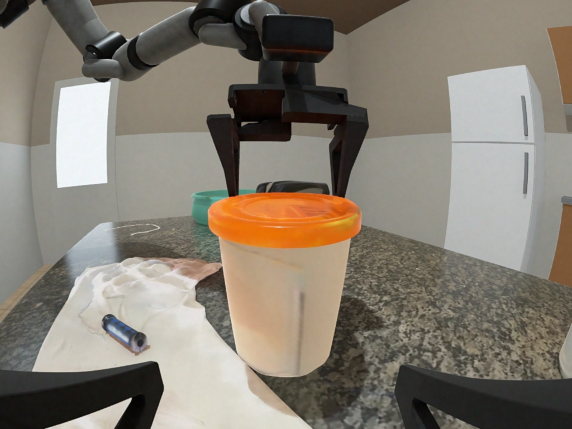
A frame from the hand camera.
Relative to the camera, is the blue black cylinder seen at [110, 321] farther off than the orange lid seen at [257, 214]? yes
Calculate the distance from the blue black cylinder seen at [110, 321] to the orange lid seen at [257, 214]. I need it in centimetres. roughly 20.0 cm
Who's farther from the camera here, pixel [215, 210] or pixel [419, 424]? pixel [215, 210]
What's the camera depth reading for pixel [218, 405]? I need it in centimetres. roughly 14.2 cm
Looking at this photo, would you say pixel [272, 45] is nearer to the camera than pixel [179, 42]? yes
